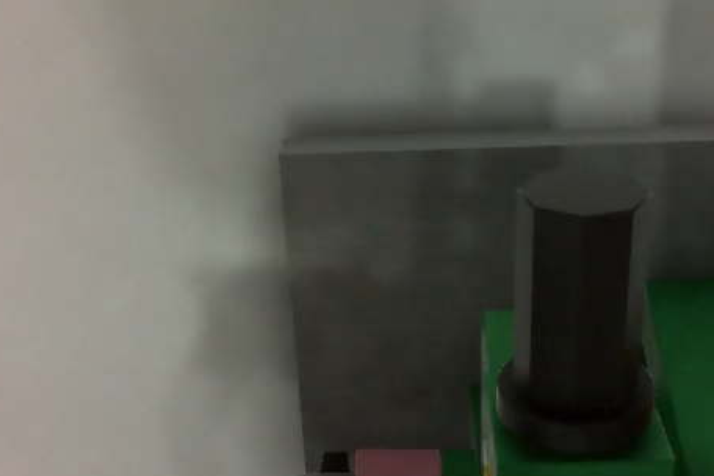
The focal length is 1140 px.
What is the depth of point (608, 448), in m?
0.15
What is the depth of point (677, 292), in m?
0.25
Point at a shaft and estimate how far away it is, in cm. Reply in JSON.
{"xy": [550, 373], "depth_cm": 15.2}
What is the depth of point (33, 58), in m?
0.24
